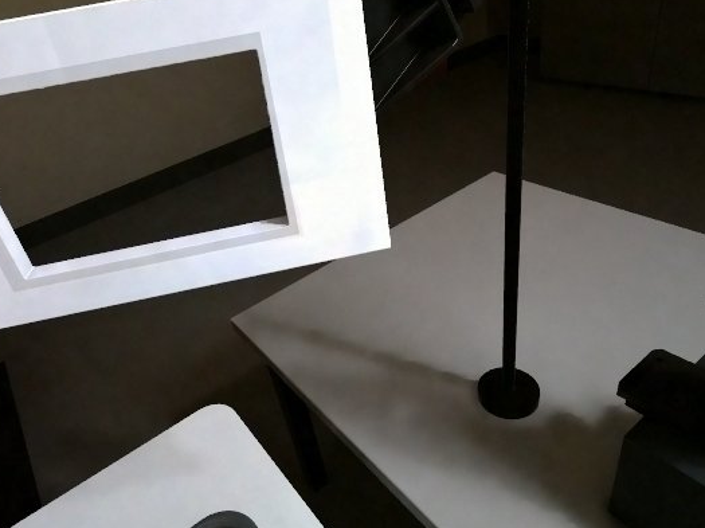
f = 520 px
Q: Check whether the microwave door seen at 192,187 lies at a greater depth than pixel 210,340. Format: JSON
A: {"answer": false}
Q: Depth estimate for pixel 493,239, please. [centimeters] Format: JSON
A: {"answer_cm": 91.0}
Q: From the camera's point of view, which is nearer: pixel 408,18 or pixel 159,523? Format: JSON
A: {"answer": "pixel 408,18"}
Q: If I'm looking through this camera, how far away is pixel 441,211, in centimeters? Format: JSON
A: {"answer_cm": 101.4}
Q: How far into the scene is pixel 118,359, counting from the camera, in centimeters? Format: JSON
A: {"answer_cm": 146.8}
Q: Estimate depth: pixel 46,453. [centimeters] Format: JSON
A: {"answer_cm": 122.1}
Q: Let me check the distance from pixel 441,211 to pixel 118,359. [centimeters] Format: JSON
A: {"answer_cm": 102.3}
